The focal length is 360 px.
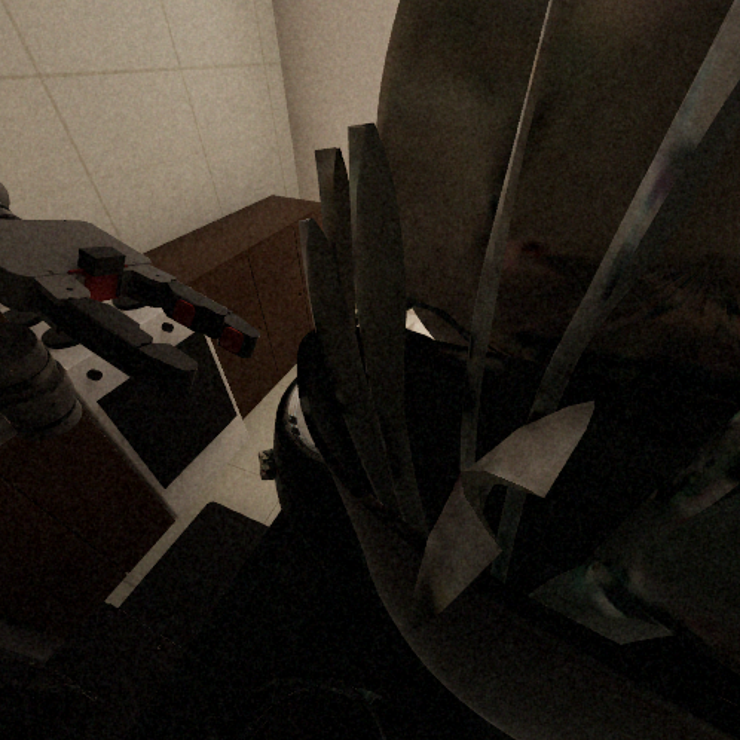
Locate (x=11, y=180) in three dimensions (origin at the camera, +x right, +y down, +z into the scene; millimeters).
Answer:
(-1272, -670, 1392)

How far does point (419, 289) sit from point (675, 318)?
0.101 metres

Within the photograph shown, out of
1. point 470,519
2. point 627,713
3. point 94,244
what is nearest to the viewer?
point 470,519

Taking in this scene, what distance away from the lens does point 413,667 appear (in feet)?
1.860

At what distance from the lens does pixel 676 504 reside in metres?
0.078

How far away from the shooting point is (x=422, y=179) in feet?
0.452

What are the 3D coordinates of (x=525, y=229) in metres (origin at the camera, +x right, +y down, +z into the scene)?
(0.051, -0.045, 0.117)

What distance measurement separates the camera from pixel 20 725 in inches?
32.59

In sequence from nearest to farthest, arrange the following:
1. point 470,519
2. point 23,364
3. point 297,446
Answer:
point 470,519 < point 297,446 < point 23,364

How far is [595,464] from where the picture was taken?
0.106 meters

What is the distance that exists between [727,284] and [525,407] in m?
0.069

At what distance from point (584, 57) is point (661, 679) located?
12.3 cm

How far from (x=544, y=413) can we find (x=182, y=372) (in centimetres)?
39.0

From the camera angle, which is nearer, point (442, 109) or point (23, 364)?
point (442, 109)

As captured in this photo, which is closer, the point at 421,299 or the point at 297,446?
the point at 421,299

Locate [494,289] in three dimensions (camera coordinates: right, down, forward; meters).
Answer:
(0.030, -0.019, 0.085)

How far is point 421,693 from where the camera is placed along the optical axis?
0.549 metres

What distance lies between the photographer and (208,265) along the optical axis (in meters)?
1.767

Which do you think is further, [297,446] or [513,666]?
[297,446]

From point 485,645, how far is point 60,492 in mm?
1584

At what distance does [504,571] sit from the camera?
12.7cm

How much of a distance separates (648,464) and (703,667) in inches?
4.00

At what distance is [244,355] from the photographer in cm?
52.2
